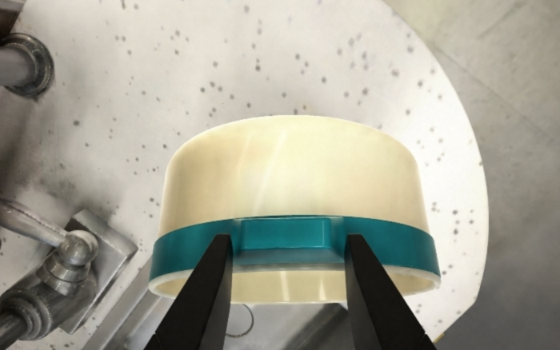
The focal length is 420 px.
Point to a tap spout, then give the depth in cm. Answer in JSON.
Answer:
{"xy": [12, 323], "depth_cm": 25.5}

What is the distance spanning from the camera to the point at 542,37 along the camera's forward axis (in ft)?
2.522

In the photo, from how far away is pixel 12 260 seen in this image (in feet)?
1.130

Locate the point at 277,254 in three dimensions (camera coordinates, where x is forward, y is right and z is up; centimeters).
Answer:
(12.0, -0.1, -2.3)

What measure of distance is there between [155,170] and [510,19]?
743 millimetres

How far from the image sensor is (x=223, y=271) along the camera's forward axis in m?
0.107

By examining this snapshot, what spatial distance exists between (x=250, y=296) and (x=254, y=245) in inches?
5.28

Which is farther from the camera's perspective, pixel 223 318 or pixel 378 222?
pixel 378 222

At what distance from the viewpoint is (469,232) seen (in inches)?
11.61

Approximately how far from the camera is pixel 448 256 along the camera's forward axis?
0.301 metres

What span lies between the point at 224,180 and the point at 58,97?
220mm

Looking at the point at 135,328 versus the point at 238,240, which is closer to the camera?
the point at 238,240

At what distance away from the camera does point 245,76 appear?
28.7 cm

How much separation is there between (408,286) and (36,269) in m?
0.247

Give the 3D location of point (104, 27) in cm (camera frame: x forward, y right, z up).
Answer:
(29.0, -12.0, 10.1)

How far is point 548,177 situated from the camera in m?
0.827

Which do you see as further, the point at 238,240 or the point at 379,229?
the point at 379,229

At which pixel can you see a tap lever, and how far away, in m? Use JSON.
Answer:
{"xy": [81, 249], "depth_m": 0.277}

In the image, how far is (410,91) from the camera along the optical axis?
277mm
